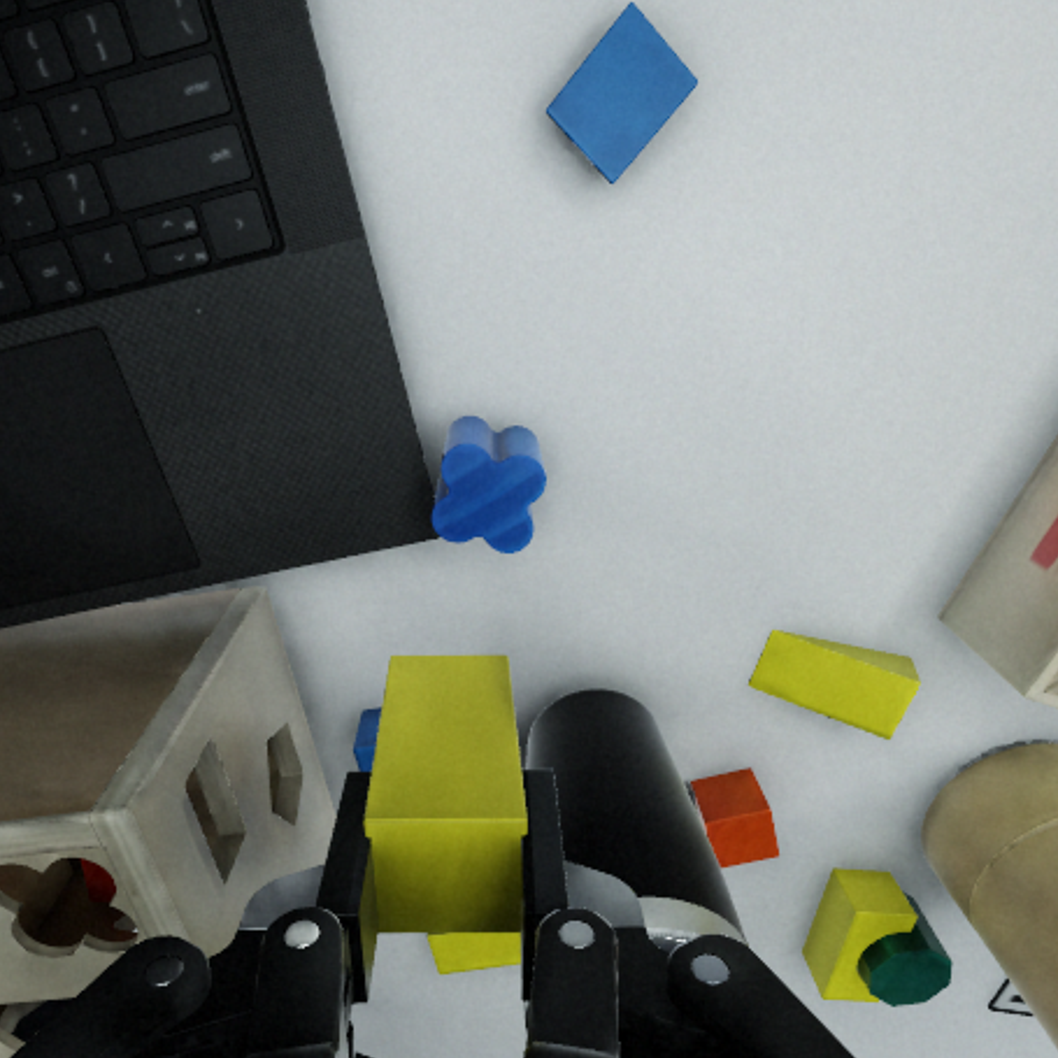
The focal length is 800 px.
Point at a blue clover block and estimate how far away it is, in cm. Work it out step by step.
Position in the image: (489, 508)
Opposite edges: (439, 474), (539, 495)
Size in pixels = √((539 − 439)² + (495 − 474)²) = 102 px
True size ≈ 3.4 cm
Distance from the camera = focal length × true size ÷ size in pixels = 800 × 3.4 ÷ 102 = 26.7 cm
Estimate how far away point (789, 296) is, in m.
0.282
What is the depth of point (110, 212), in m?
0.258
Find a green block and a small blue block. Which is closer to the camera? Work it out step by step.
Green block: pixel (889, 956), depth ≈ 37.5 cm
Small blue block: pixel (628, 80), depth ≈ 23.7 cm
Depths: 23.7 < 37.5
Answer: small blue block
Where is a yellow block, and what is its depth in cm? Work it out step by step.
Position in the image: (463, 870)
Opposite edges: (367, 794), (522, 794)
Size in pixels = 522 − 367 = 155 px
True size ≈ 2.8 cm
Distance from the camera = focal length × true size ÷ size in pixels = 800 × 2.8 ÷ 155 = 14.5 cm
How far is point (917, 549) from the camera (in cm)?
32.5
